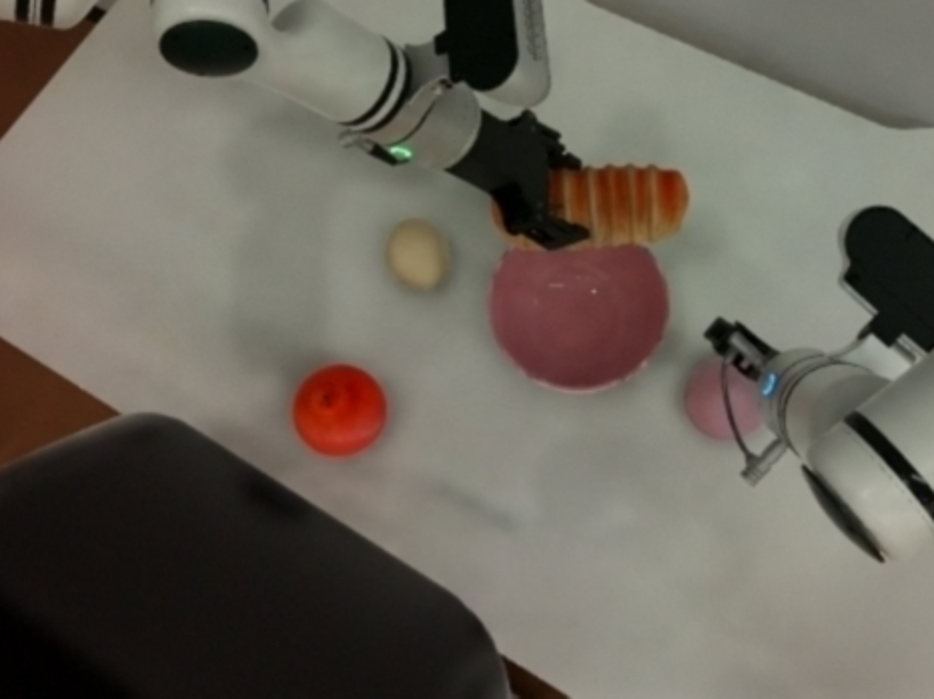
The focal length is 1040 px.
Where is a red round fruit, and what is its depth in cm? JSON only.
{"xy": [345, 403], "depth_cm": 83.2}
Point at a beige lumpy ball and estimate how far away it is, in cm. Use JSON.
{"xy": [425, 251], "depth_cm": 90.6}
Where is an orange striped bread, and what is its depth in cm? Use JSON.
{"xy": [592, 205], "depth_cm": 75.6}
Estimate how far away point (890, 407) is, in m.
0.419
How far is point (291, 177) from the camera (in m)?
1.005
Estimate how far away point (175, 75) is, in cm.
106.6
